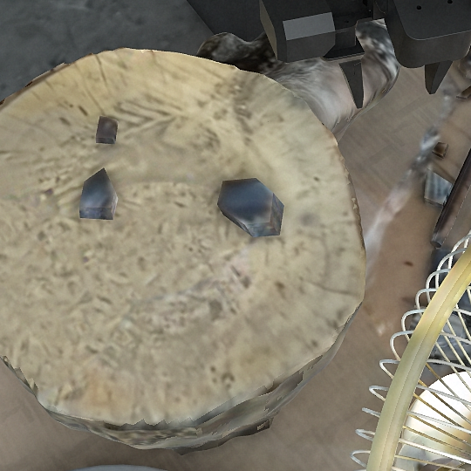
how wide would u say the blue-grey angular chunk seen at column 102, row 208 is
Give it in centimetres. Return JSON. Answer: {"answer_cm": 2.7}
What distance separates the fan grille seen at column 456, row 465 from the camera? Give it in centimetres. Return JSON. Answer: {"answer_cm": 72.1}
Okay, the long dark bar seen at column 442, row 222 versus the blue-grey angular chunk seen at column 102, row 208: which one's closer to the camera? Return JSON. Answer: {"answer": "blue-grey angular chunk"}
